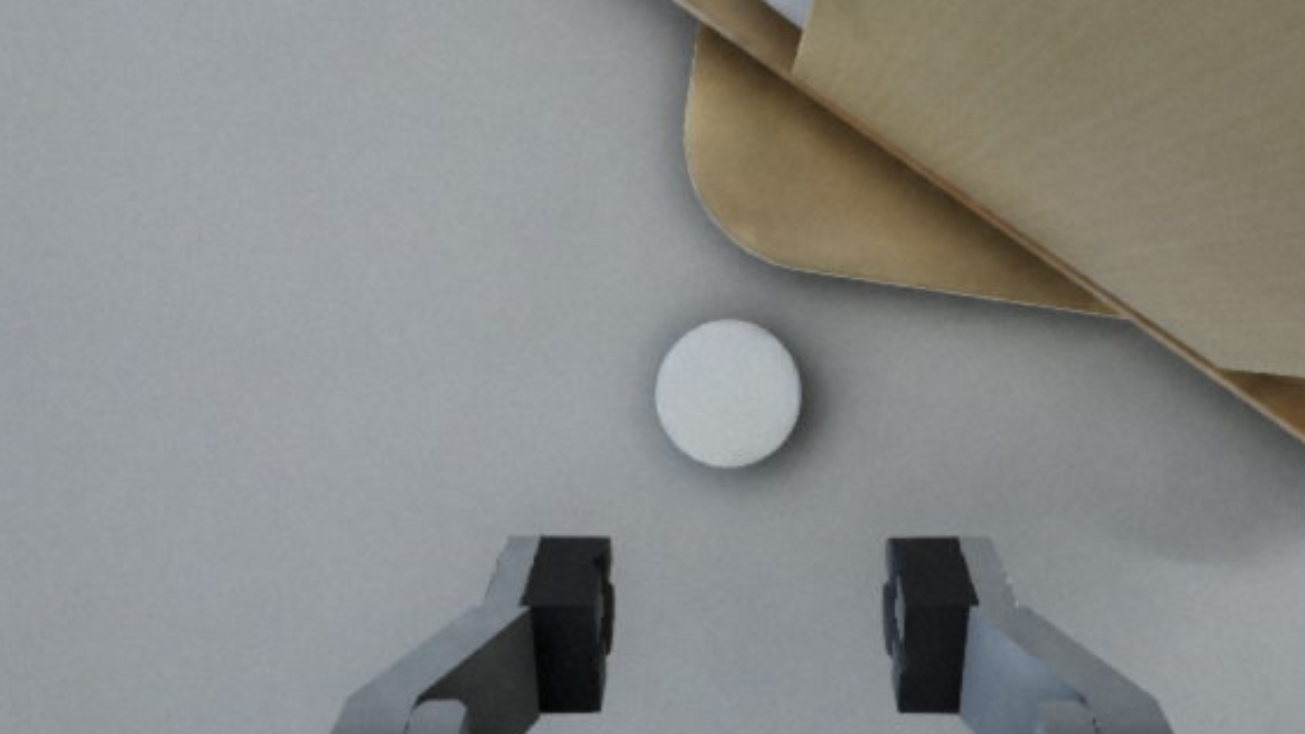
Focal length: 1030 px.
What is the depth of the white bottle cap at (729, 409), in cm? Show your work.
Actual span ≈ 2.9 cm
Edge pixels: (729, 319), (729, 466)
Span in the image = 466 − 319 = 147 px
Distance = focal length × actual span / span in the image = 1030 × 2.9 / 147 = 20.3 cm
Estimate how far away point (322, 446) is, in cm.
21.0
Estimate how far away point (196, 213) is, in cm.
21.3
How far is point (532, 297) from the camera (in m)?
0.213
